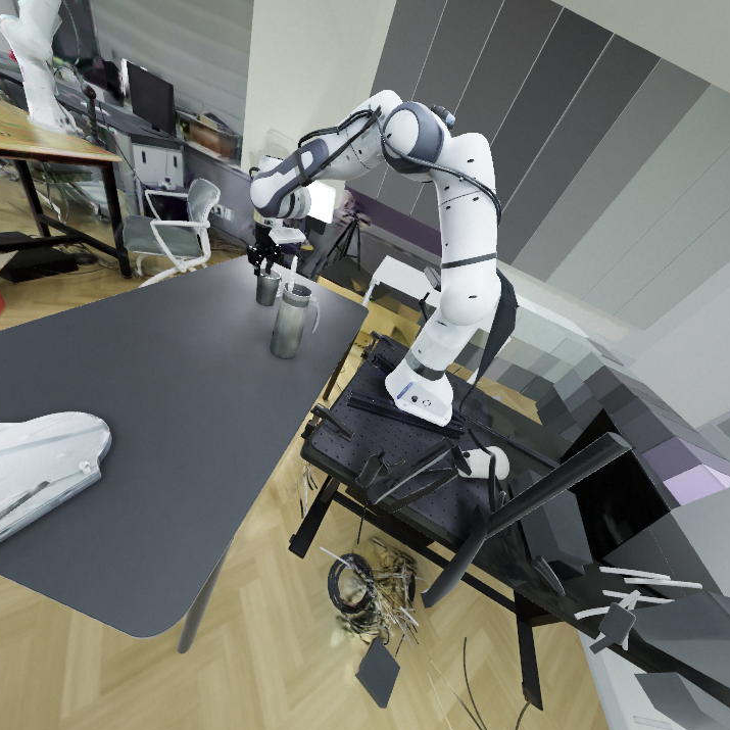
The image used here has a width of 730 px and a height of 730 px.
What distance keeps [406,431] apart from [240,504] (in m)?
0.443

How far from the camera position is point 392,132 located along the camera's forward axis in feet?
1.581

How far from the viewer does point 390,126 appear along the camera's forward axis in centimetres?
48.3

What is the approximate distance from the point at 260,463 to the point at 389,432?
13.07 inches

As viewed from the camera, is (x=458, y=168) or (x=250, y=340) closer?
(x=458, y=168)

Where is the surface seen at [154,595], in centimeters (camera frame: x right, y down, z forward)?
(-30.5, 33.5, 37.0)

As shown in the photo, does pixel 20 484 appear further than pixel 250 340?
No

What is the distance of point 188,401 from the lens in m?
0.613

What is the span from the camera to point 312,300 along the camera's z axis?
763 millimetres

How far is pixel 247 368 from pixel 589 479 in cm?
104.8

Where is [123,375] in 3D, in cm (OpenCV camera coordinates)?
(-56.6, 2.5, 60.1)

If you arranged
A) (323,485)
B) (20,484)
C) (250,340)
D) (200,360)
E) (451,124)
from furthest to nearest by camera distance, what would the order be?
(323,485), (250,340), (200,360), (451,124), (20,484)

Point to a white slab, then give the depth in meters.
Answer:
(5, 463), 0.397 meters

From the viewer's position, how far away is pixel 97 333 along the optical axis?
0.659 meters

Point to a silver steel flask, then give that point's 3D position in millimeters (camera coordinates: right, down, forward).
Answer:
(303, 298), at (-172, -183, 730)

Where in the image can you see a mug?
(264, 279)

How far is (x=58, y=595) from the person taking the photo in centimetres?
33.8

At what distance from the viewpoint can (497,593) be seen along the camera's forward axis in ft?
4.015

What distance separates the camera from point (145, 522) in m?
0.425

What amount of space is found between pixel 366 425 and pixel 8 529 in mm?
612
